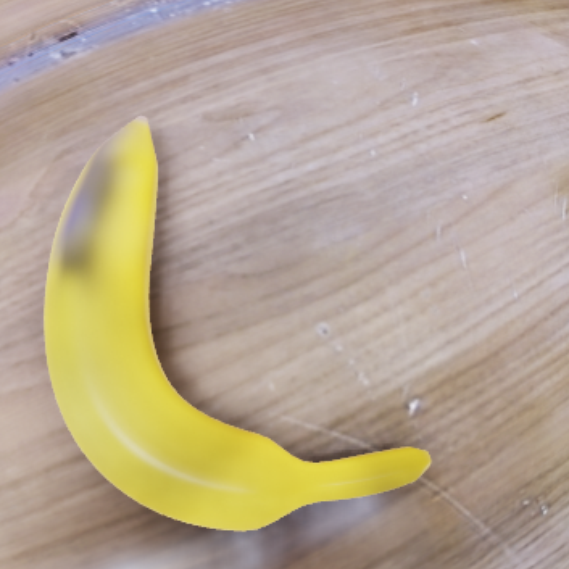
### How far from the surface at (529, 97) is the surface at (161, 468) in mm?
roughly 254 millimeters

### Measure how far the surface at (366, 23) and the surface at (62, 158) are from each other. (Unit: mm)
Close to 169 millimeters.

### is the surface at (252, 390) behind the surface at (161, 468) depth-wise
Yes.

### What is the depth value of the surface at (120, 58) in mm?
I'd estimate 229 millimeters.

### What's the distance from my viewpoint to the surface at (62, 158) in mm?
Roughly 208 millimeters from the viewpoint.

